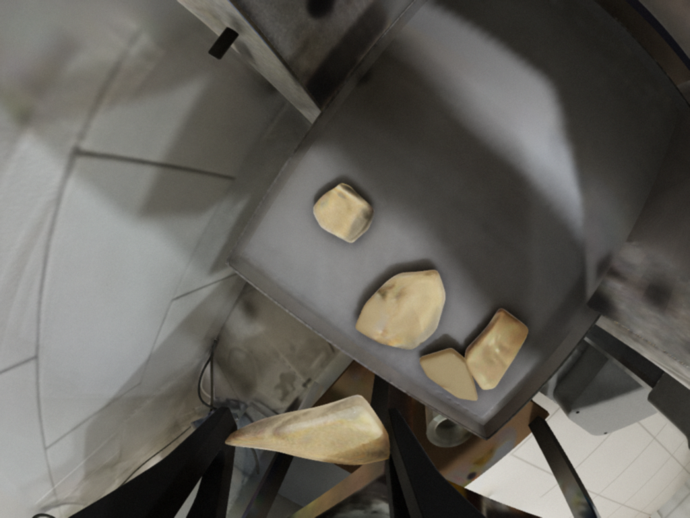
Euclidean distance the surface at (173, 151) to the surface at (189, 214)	14.6cm.
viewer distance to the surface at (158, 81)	23.7cm.
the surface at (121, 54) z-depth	17.6cm.
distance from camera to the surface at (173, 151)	33.3cm.
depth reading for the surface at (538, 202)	24.6cm.
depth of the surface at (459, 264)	26.7cm.
